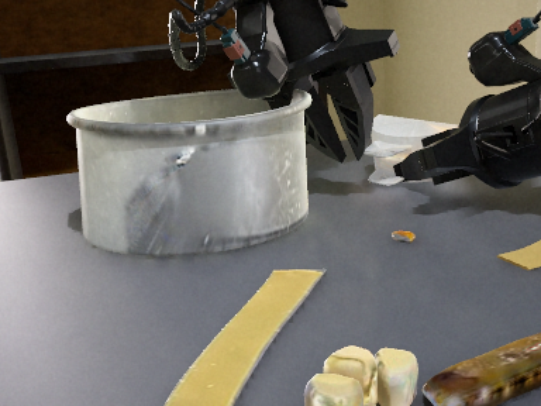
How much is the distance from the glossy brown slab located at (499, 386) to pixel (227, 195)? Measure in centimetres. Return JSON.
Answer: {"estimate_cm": 23.6}
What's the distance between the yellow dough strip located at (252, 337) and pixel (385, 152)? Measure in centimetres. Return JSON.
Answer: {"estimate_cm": 30.6}
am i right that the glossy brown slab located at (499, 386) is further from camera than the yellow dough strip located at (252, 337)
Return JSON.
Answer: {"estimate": false}
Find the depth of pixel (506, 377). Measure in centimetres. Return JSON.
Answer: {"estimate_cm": 25.7}
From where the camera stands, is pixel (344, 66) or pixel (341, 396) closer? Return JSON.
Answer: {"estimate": "pixel (341, 396)"}
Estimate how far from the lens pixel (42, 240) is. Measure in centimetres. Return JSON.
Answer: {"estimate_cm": 51.0}
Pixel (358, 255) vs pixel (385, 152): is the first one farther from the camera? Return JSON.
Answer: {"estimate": false}
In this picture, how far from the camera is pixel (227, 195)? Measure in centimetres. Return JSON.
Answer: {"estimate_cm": 44.6}
